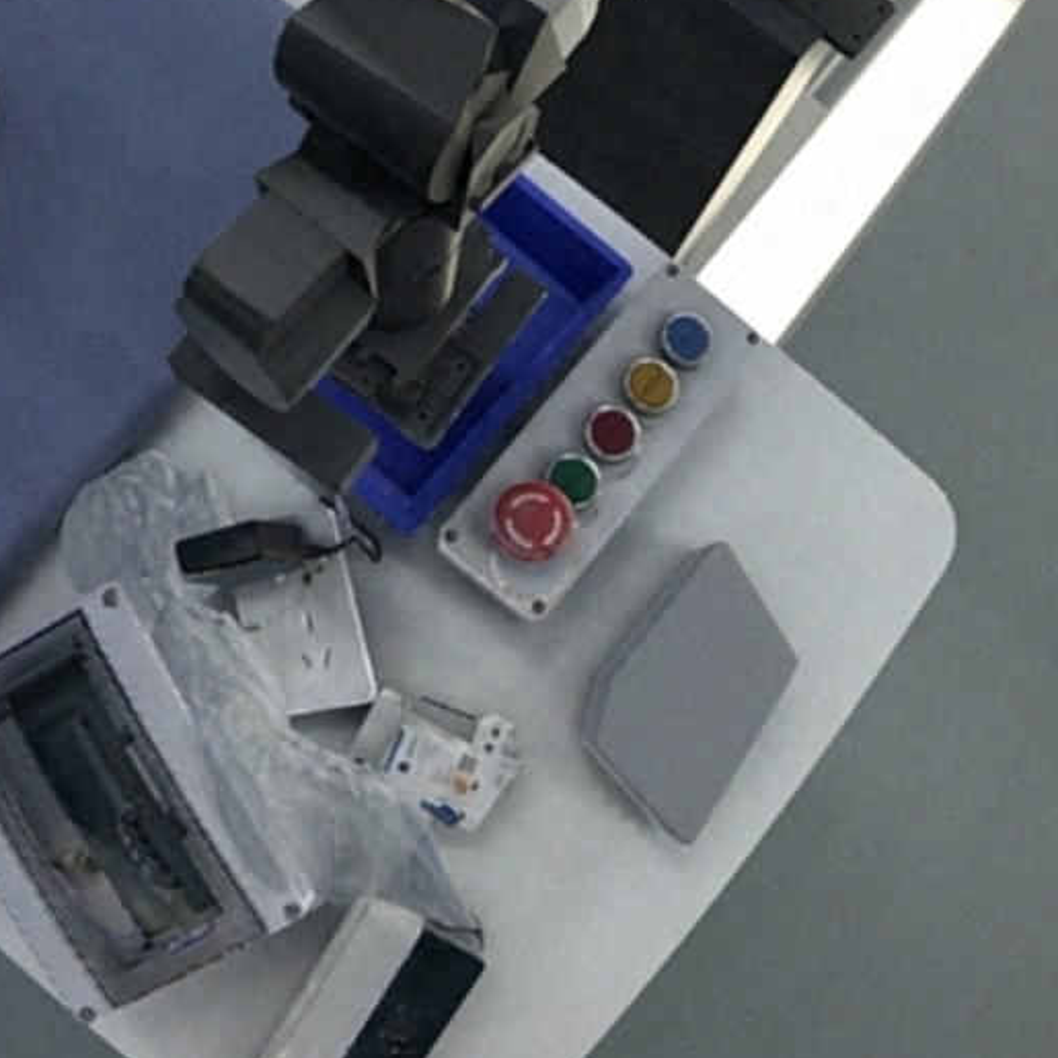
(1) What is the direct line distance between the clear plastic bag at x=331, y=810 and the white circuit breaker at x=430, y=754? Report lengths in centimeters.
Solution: 6.3 cm
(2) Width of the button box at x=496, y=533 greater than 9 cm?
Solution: nope
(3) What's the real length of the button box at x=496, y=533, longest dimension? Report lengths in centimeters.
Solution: 20.6 cm
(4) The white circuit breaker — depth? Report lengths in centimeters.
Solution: 50.0 cm
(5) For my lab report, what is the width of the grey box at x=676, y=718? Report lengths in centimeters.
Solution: 12.5 cm
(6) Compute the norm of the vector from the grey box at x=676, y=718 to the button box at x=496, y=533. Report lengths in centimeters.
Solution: 13.8 cm
